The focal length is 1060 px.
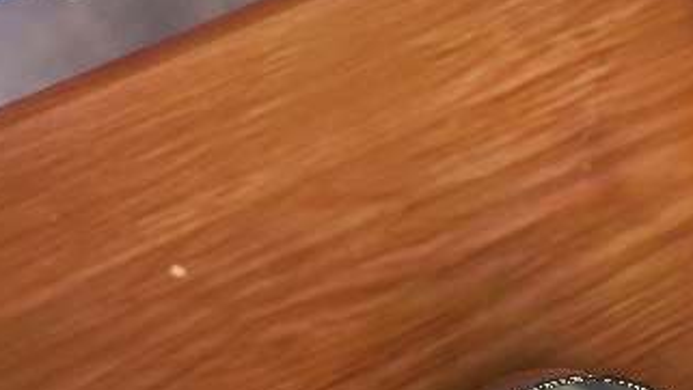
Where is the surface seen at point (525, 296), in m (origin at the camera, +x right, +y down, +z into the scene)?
(0.073, 0.041, 0.429)

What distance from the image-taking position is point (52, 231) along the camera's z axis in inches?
15.32

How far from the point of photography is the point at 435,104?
410mm

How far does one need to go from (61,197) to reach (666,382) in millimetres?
259

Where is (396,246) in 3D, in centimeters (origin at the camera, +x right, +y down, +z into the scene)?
(2.0, 2.0, 41.5)

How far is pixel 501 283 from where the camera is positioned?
0.43m

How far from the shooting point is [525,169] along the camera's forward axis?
0.42m

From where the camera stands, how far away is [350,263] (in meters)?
0.41

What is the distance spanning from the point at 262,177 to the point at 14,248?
0.303ft

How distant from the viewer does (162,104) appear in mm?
390

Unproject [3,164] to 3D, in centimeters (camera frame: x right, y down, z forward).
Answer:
(-12.2, -1.1, 38.2)

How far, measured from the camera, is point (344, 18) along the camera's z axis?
398mm

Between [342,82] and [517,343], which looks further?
[517,343]

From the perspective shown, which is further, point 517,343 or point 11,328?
point 517,343

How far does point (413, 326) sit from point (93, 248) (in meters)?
0.13

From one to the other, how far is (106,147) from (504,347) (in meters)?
0.18

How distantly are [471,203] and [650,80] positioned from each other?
0.296 feet

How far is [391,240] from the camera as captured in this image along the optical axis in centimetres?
41.5

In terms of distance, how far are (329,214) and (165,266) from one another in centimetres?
6.4

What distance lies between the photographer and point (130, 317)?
0.40 meters
